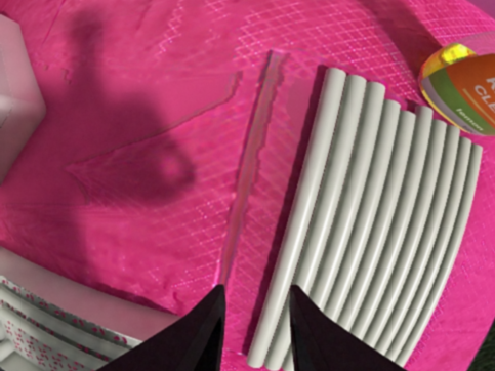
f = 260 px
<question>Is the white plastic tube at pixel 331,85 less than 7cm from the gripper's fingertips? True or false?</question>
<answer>False.</answer>
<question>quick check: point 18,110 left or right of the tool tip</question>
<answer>left</answer>
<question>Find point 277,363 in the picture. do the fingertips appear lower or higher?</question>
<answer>Higher.</answer>
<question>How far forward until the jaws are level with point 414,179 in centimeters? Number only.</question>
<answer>9.9</answer>
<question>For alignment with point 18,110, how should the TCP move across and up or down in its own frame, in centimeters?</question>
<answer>24.2 to the left, 10.7 up</answer>
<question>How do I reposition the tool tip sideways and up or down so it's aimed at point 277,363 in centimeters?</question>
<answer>1.7 to the right, 14.5 down</answer>
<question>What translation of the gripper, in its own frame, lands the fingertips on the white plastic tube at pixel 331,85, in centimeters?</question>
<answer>5.7 to the right, 9.7 up, 12.1 forward</answer>
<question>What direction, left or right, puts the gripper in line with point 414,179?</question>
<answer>right</answer>
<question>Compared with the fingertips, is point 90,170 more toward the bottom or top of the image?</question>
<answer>Top.</answer>
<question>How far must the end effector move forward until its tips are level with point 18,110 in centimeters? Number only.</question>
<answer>10.0</answer>
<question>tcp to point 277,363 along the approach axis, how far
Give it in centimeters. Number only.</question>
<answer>5.1</answer>
